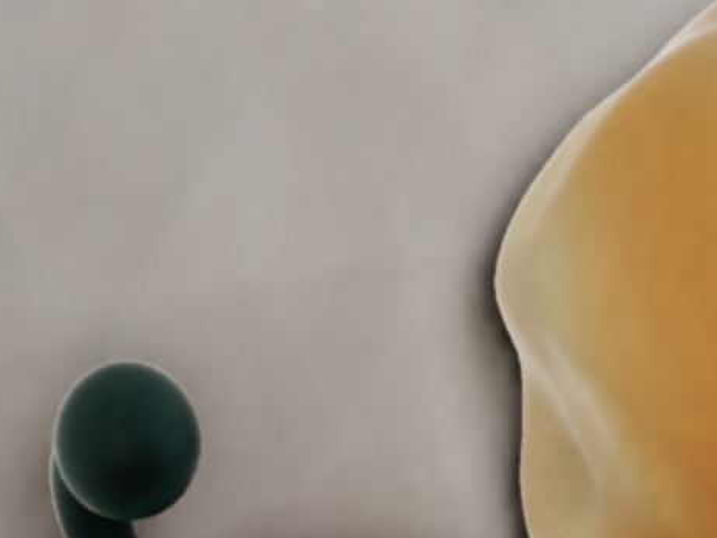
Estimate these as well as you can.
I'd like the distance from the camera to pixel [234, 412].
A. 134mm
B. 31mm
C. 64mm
A
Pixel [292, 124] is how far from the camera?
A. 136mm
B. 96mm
A
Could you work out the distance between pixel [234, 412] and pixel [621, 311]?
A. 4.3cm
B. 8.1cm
A
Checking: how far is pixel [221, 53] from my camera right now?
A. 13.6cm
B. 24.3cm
A
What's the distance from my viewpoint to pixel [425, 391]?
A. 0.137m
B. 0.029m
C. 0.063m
A
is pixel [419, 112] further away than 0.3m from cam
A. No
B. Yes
A
